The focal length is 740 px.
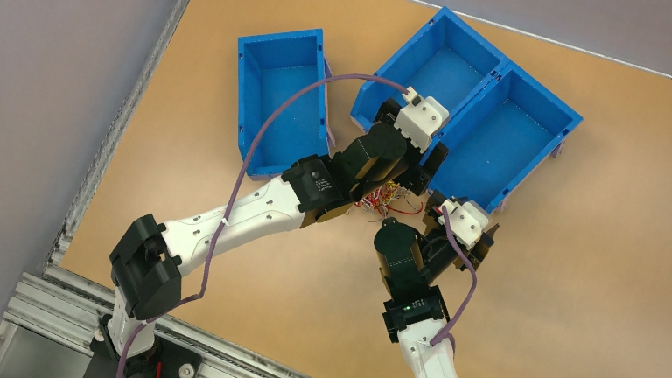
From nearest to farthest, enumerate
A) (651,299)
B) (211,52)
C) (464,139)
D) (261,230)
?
(261,230) → (651,299) → (464,139) → (211,52)

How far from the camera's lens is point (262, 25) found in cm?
143.9

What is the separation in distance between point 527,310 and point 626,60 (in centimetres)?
48.3

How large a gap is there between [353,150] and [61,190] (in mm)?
702

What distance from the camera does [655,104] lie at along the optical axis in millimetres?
1278

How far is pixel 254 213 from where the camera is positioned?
0.942 metres

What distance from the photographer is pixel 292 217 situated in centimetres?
95.5

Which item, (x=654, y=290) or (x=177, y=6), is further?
(x=177, y=6)

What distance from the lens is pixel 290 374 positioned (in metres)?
1.265

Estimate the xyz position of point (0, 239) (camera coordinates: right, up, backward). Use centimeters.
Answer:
(-58.6, -8.8, -129.0)

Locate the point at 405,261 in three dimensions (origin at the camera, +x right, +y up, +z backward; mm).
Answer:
(90, -94, -960)

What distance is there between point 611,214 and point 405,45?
0.449 meters

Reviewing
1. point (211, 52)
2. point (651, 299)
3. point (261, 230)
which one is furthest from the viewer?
point (211, 52)

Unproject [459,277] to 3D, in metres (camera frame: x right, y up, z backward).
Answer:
(0.210, -0.150, -1.251)

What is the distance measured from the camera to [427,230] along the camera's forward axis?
43.12 inches

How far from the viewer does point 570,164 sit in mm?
1273

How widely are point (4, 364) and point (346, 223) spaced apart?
67.2 cm

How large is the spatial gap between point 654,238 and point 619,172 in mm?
123

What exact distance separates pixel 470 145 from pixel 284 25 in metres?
0.432

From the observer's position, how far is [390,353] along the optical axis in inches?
48.65

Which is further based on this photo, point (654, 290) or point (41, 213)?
point (41, 213)

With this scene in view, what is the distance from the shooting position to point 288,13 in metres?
1.437

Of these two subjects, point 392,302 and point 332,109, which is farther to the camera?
point 332,109
